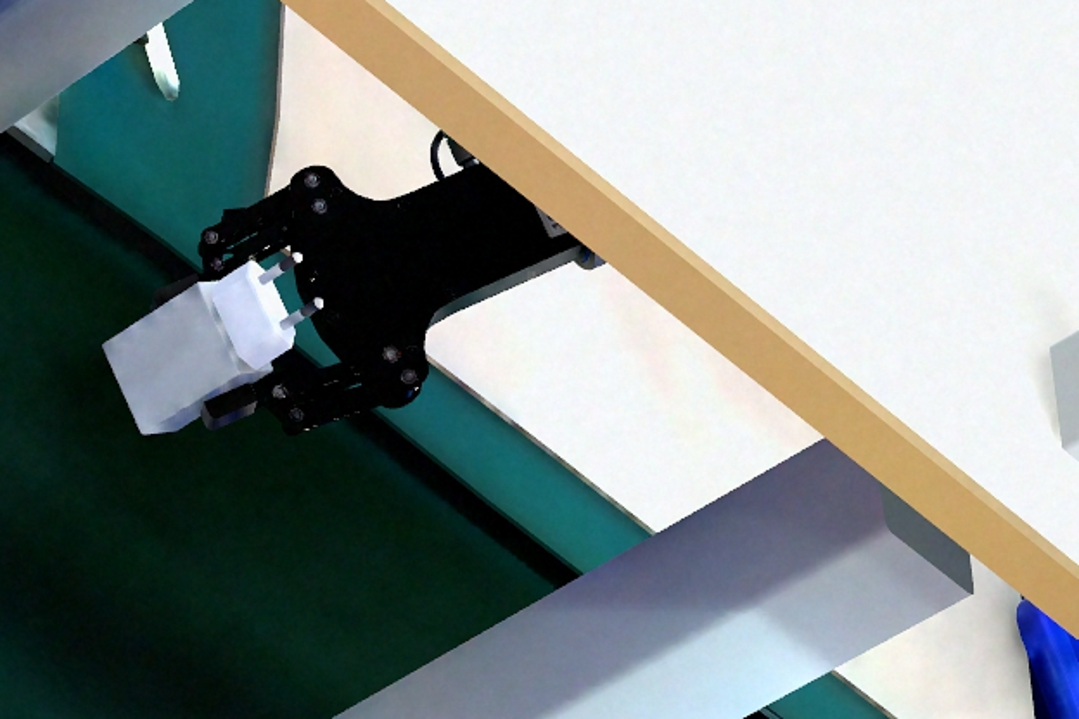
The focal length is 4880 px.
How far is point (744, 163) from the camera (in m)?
1.178
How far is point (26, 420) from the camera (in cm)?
174.2
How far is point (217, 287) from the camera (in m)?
1.735
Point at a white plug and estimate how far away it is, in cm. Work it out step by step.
Pixel: (217, 324)
Edges: (124, 396), (279, 298)
Apparent span = sqrt((279 - 124)**2 + (396 - 298)**2) = 183 px
True span ~ 6.9 cm
Distance = focal length * true span / apparent span = 4880 * 6.9 / 183 = 184.0 cm
